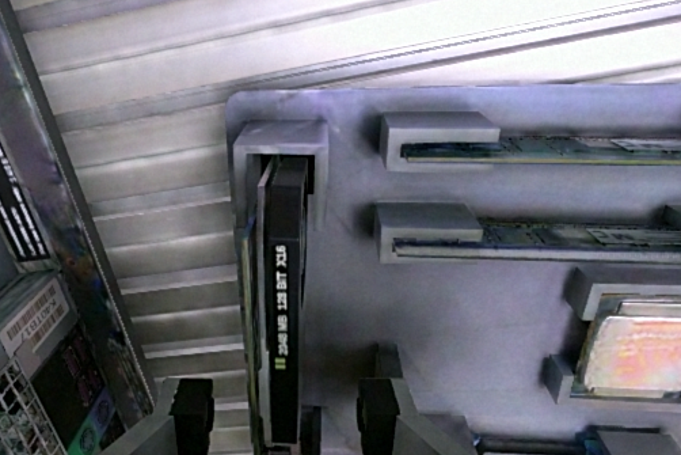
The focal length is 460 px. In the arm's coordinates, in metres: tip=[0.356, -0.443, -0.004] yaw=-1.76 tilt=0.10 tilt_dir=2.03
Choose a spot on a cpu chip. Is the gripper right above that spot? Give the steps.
Cpu chip: at (639, 351)
Spot straight below the gripper: (293, 308)
Error right in the picture ≈ 0.141 m
Error up in the picture ≈ -0.016 m
Picture right, in the arm's axes = (cos(yaw), sin(yaw)) = (cos(-1.76), sin(-1.76)) = (-0.188, -0.982)
Picture up, in the arm's axes = (-sin(yaw), cos(yaw)) = (0.982, -0.188)
Move = error right * picture right + error up * picture up = 0.141 * (-0.188, -0.982) + (-0.016) * (0.982, -0.188) = (-0.042, -0.135) m
Target = tip + move = (0.356, -0.443) + (-0.042, -0.135) = (0.314, -0.578) m
Length of the move = sqrt((-0.042)^2 + (-0.135)^2) = 0.141 m
Lined up (within 0.02 m)? 0.141 >= 0.02, so no
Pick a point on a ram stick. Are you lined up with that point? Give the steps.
Ram stick: at (525, 234)
Spot straight below the gripper: (293, 308)
Error right in the picture ≈ 0.086 m
Error up in the picture ≈ 0.037 m
Picture right, in the arm's axes = (cos(yaw), sin(yaw)) = (cos(-1.76), sin(-1.76)) = (-0.188, -0.982)
Picture up, in the arm's axes = (-sin(yaw), cos(yaw)) = (0.982, -0.188)
Move = error right * picture right + error up * picture up = 0.086 * (-0.188, -0.982) + 0.037 * (0.982, -0.188) = (0.020, -0.091) m
Target = tip + move = (0.356, -0.443) + (0.020, -0.091) = (0.376, -0.534) m
Length of the move = sqrt(0.020^2 + (-0.091)^2) = 0.093 m
Lined up (within 0.02 m)? 0.093 >= 0.02, so no
